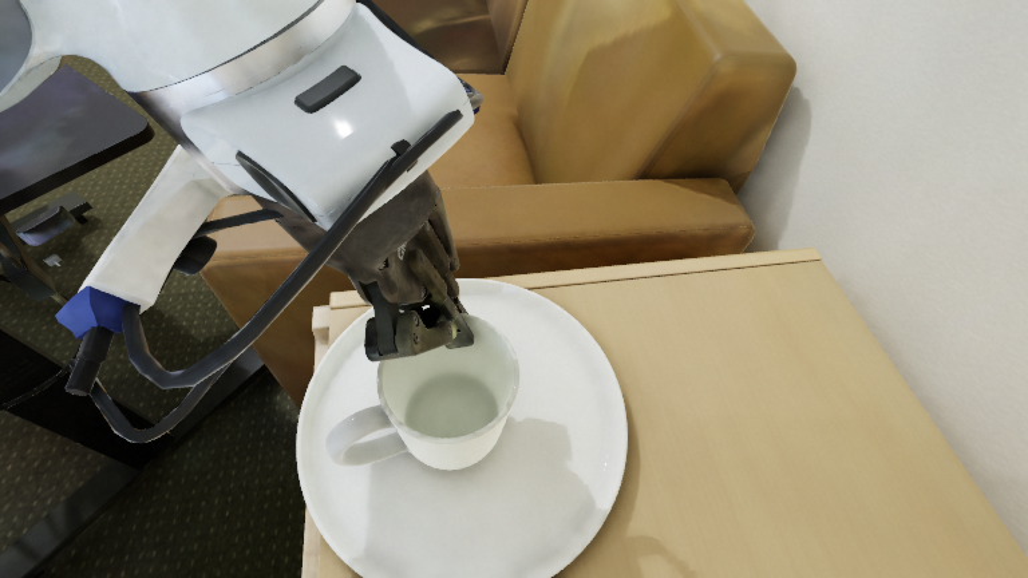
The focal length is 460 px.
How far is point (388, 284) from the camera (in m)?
0.231
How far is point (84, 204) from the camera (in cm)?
131.1
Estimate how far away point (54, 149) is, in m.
0.518
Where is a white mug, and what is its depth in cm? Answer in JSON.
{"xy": [427, 391], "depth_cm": 38.0}
